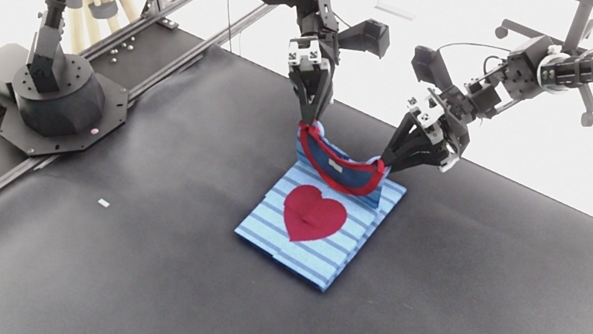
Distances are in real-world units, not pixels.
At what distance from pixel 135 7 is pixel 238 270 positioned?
0.731 m

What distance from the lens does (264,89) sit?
107.0 cm

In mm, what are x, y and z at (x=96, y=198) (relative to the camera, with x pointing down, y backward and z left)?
(48, -889, 307)

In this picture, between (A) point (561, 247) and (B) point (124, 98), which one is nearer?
(A) point (561, 247)

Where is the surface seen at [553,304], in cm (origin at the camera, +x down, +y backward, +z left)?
(17.9, -75.1, -33.5)

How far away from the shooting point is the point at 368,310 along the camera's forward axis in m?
0.749

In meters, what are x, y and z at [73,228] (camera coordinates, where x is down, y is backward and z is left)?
(0.091, -0.849, 0.327)

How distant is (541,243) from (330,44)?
1.378 ft

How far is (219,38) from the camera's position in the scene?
3.773 feet

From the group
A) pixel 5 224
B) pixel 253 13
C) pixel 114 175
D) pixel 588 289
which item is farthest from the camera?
pixel 253 13

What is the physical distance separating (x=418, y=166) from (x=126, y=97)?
0.515 m

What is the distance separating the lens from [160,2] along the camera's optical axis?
3.981 ft

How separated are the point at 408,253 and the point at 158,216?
36.9 cm

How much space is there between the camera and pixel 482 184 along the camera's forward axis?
89.9 centimetres

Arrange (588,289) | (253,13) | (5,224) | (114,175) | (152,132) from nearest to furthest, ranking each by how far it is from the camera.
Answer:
(588,289), (5,224), (114,175), (152,132), (253,13)

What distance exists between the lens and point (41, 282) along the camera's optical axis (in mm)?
785

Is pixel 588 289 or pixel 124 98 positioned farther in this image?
pixel 124 98

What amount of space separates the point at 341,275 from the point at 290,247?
3.13 inches

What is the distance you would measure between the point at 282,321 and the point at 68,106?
0.481 m

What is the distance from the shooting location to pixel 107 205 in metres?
0.877

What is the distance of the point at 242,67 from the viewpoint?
1.119m

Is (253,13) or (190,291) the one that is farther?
(253,13)

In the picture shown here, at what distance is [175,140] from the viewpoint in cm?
97.9
